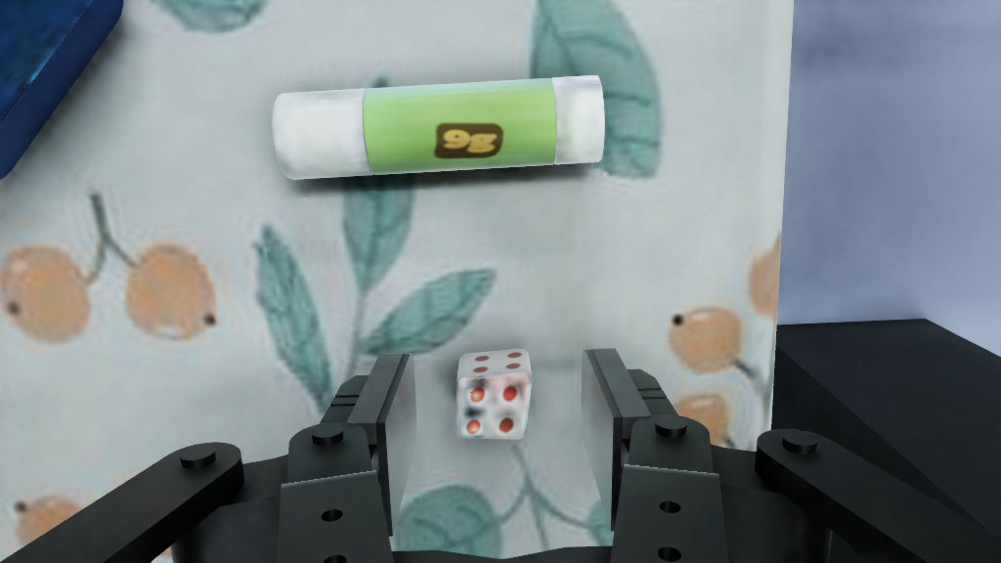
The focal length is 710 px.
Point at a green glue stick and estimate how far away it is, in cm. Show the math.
Pixel: (416, 115)
Endpoints: (363, 132), (604, 118)
Apparent span = sqrt((604 - 363)^2 + (132 - 118)^2) = 241 px
Physical span: about 4.8 cm
Depth = focal length * physical span / apparent span = 710 * 4.8 / 241 = 14.1 cm
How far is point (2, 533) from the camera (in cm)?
18.3
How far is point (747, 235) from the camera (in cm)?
16.5
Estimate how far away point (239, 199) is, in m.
0.16
